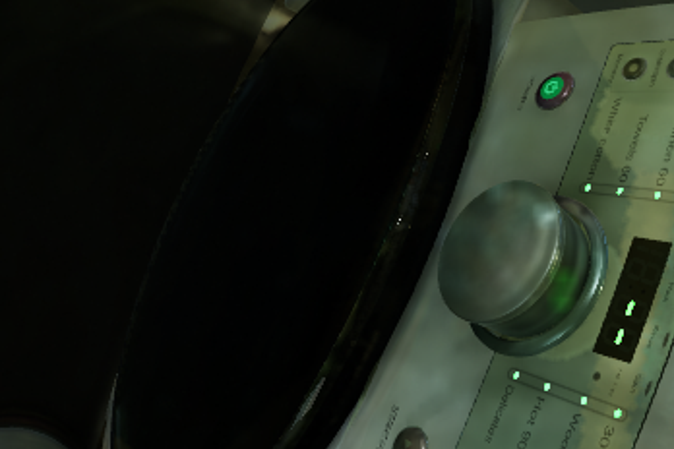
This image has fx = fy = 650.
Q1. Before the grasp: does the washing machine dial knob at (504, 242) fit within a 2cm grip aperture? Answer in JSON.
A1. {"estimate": false}

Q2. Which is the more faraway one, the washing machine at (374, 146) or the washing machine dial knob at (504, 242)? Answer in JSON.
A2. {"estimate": "washing machine"}

